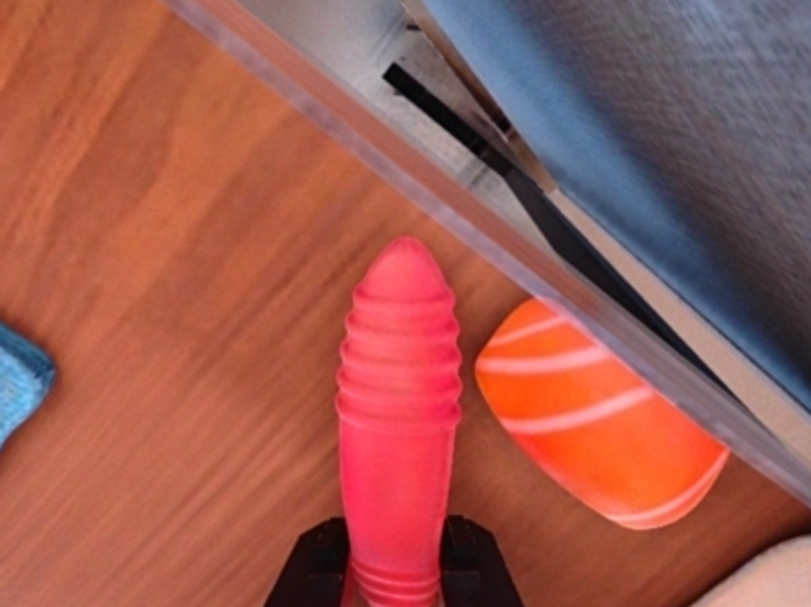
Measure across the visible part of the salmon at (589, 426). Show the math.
Real size ≈ 2.8 cm
Endpoints: (550, 476), (632, 373)
Size in the image = √((632 − 550)² + (476 − 373)²) = 132 px
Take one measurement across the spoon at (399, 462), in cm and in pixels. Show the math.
Real size ≈ 2.0 cm
Endpoints: (340, 462), (452, 462)
Size in the image = 452 − 340 = 112 px
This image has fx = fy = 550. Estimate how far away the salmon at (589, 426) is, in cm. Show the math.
Distance from the camera = focal length × real size / size in the image = 550 × 2.8 / 132 = 11.7 cm
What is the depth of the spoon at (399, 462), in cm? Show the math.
Distance from the camera = focal length × real size / size in the image = 550 × 2.0 / 112 = 9.8 cm
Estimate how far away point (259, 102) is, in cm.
11.8
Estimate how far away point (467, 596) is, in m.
0.097
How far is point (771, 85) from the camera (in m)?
0.109
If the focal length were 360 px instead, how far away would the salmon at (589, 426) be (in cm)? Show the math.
Distance from the camera = focal length × real size / size in the image = 360 × 2.8 / 132 = 7.6 cm
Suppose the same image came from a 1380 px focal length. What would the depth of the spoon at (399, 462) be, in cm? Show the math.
Distance from the camera = focal length × real size / size in the image = 1380 × 2.0 / 112 = 24.6 cm
